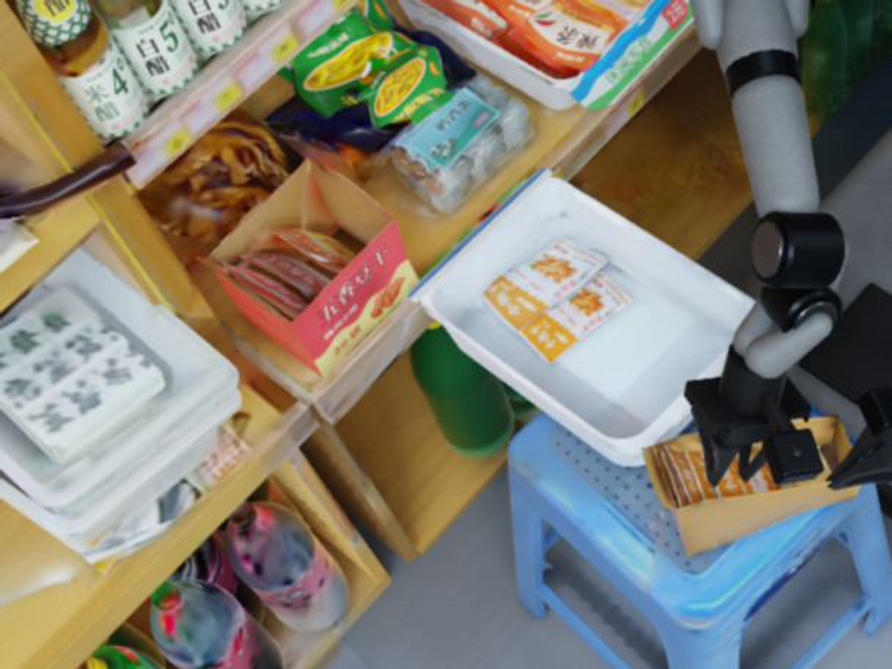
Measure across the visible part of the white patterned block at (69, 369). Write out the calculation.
Real span: about 13.8 cm
Edges: (16, 423), (112, 327)
Apparent span = sqrt((112 - 16)^2 + (423 - 327)^2) = 136 px
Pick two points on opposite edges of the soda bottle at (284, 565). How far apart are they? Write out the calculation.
Real span: about 9.6 cm
Edges: (256, 592), (315, 537)
Apparent span = sqrt((315 - 256)^2 + (592 - 537)^2) = 81 px
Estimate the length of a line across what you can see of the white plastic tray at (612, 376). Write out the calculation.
Real span: about 21.9 cm
Edges: (521, 394), (643, 230)
Apparent span = sqrt((643 - 521)^2 + (394 - 230)^2) = 204 px
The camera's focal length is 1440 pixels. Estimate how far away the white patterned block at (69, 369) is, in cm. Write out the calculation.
Depth = focal length * real span / apparent span = 1440 * 13.8 / 136 = 146.1 cm
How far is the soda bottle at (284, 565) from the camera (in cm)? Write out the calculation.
Depth = focal length * real span / apparent span = 1440 * 9.6 / 81 = 170.7 cm
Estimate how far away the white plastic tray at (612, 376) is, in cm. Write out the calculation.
Depth = focal length * real span / apparent span = 1440 * 21.9 / 204 = 154.6 cm
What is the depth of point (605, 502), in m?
1.47
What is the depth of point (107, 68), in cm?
123.2
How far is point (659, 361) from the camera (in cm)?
152.4
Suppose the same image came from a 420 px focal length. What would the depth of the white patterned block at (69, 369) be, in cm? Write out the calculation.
Depth = focal length * real span / apparent span = 420 * 13.8 / 136 = 42.6 cm
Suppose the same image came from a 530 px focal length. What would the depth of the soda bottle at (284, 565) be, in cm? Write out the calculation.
Depth = focal length * real span / apparent span = 530 * 9.6 / 81 = 62.8 cm
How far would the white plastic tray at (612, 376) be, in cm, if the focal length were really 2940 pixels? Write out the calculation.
Depth = focal length * real span / apparent span = 2940 * 21.9 / 204 = 315.6 cm
